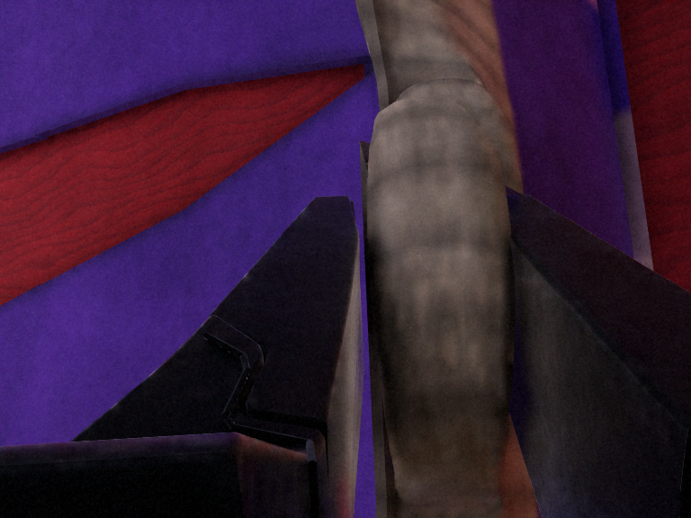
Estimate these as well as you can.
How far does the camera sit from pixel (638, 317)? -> 77 mm
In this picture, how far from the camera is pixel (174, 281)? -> 297 mm
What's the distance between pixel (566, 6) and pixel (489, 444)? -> 109 mm
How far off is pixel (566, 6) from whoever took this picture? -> 181 mm
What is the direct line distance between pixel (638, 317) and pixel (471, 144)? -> 26 mm
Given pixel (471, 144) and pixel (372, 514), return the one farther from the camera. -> pixel (372, 514)
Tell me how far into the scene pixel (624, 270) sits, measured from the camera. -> 86 mm
